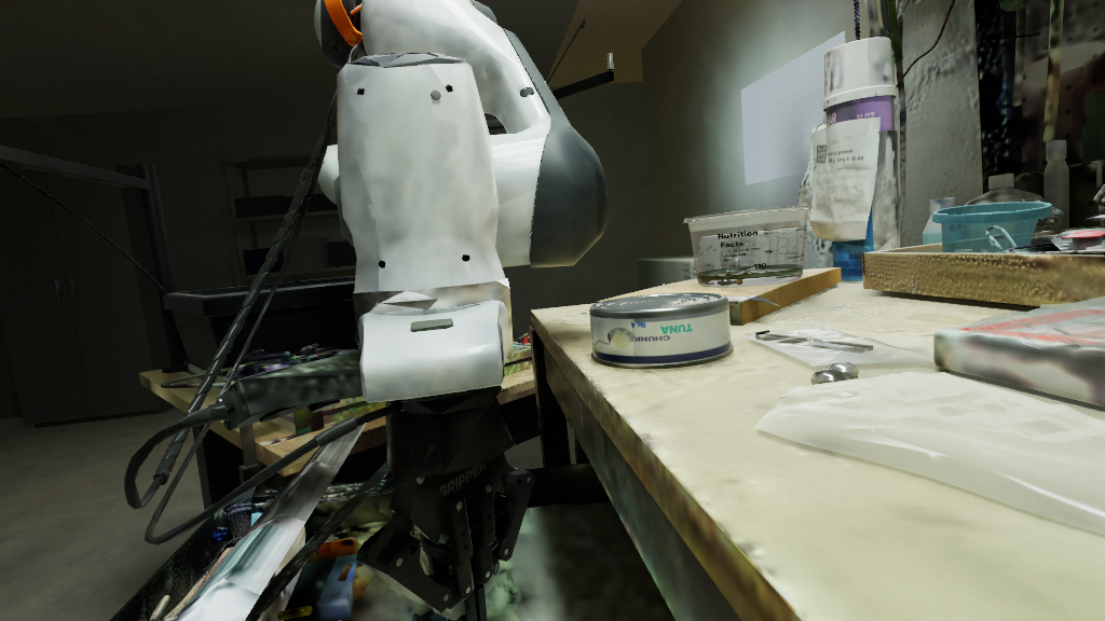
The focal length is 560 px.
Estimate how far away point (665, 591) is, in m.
0.23
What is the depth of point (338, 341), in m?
1.15
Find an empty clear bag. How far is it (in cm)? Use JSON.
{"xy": [1034, 468], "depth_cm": 14.1}
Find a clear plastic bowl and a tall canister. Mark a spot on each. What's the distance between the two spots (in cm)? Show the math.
Clear plastic bowl: at (772, 238), depth ≈ 48.6 cm
Tall canister: at (860, 202), depth ≈ 59.6 cm
Gap across the image ≈ 14.7 cm
Depth gap = 59.6 − 48.6 = 11.0 cm
Straight-line distance = √(gap across the image² + depth gap²) = √(14.7² + 11.0²) = 18.4 cm
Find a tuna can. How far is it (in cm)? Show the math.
Location: (621, 323)
Opposite edges: (591, 335), (730, 327)
Size in pixels = √((730 − 591)² + (335 − 327)²) = 139 px
Physical size ≈ 8.1 cm
Distance from the camera = focal length × physical size ÷ size in pixels = 560 × 8.1 ÷ 139 = 32.6 cm
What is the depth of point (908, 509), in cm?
14.0
